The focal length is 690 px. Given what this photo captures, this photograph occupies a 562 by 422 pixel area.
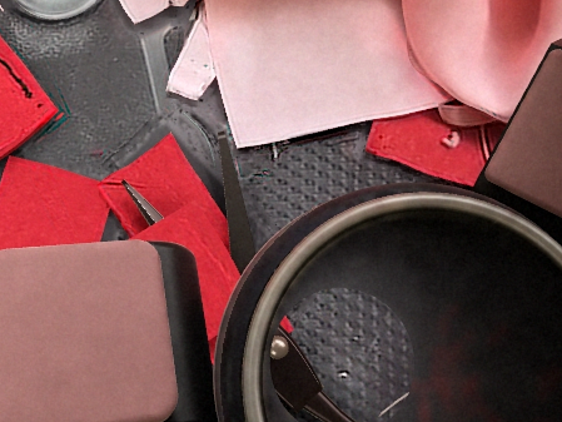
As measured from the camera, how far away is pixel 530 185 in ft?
0.288

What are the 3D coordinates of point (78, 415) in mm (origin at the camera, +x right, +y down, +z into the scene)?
(-22, 22, 74)

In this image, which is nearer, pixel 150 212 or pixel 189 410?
pixel 189 410

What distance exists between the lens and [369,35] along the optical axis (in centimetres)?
24.9

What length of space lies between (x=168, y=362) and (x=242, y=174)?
165 mm

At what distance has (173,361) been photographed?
80mm

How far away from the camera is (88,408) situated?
7.5 cm

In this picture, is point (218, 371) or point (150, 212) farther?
point (150, 212)

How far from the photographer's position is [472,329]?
0.359 feet

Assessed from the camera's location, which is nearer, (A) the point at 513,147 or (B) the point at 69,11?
(A) the point at 513,147

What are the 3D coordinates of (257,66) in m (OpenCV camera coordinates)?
(-0.008, -0.051, 0.245)

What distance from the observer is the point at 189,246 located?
22.3cm

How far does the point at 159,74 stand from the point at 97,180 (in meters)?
0.044

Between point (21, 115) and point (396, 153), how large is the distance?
129mm

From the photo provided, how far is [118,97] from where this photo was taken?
0.243 metres

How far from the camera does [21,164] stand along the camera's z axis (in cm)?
23.5

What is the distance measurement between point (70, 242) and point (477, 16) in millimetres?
158

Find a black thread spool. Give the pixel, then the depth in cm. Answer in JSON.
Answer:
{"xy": [521, 329], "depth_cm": 8.4}
